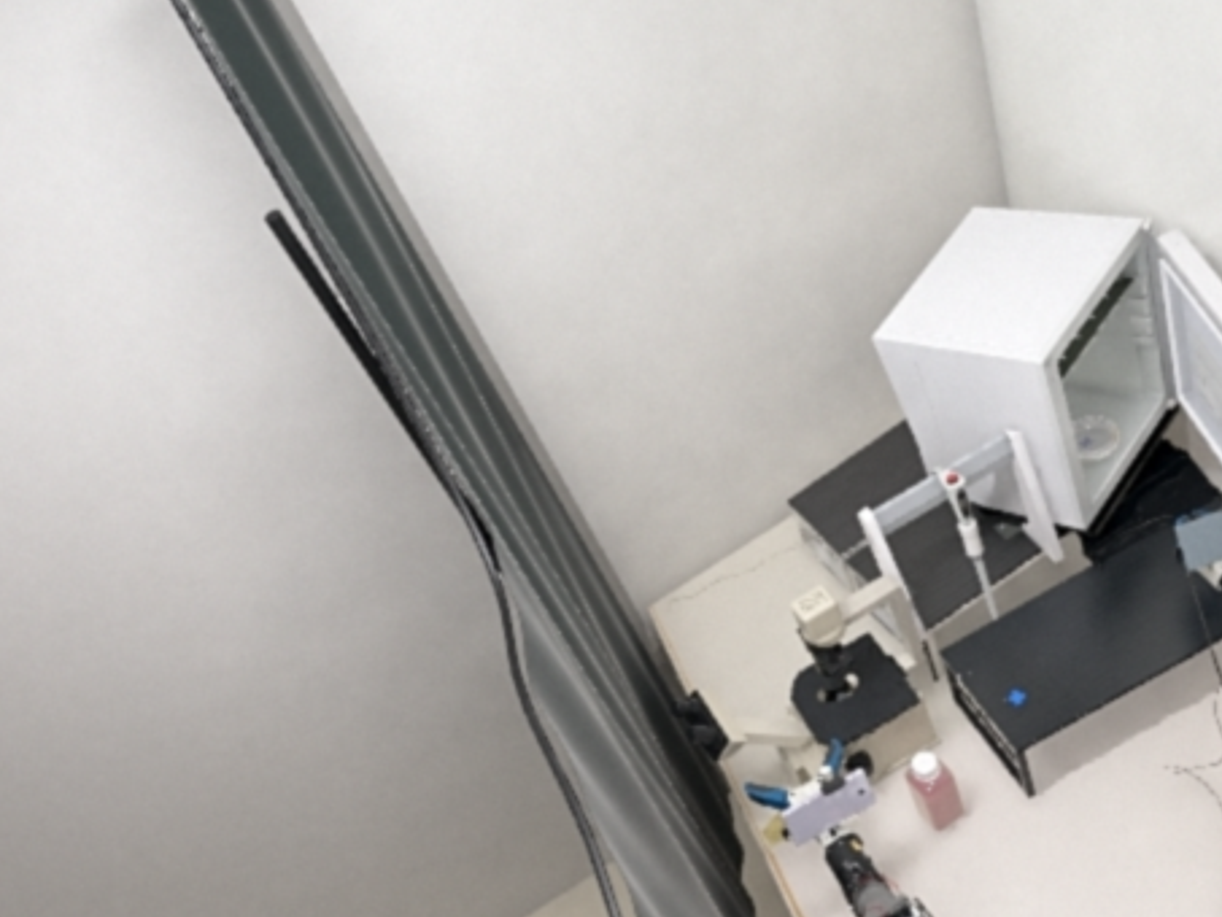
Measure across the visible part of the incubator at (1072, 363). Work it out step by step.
True size ~ 53.0 cm
Opposite edges: (1059, 213), (1087, 536)
Apparent size = sqrt((1087 - 1059)**2 + (536 - 213)**2) = 324 px
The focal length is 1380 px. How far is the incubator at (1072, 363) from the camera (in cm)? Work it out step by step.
Distance from the camera = focal length * true size / apparent size = 1380 * 53.0 / 324 = 225.7 cm
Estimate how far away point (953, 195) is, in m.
2.49
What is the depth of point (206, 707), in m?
2.54
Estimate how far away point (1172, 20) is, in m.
1.85
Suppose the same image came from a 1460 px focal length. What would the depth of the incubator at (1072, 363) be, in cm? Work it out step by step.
Distance from the camera = focal length * true size / apparent size = 1460 * 53.0 / 324 = 238.8 cm
